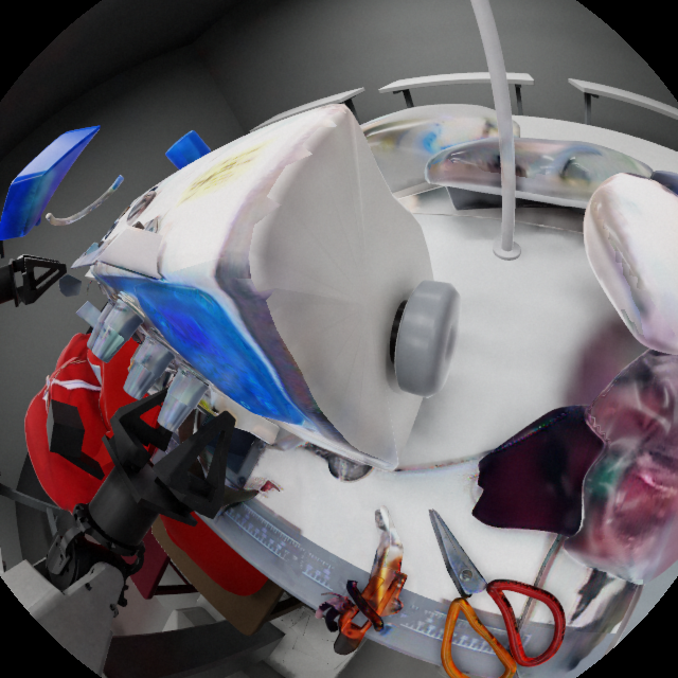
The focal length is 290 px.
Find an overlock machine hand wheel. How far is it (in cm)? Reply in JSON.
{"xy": [415, 372], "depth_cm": 13.3}
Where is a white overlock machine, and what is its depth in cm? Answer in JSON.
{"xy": [241, 246], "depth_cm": 6.2}
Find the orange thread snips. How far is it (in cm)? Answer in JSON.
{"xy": [391, 550], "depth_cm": 18.8}
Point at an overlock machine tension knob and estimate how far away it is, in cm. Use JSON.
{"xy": [111, 335], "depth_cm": 14.3}
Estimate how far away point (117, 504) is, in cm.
14.9
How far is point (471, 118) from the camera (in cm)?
38.3
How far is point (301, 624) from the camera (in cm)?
48.4
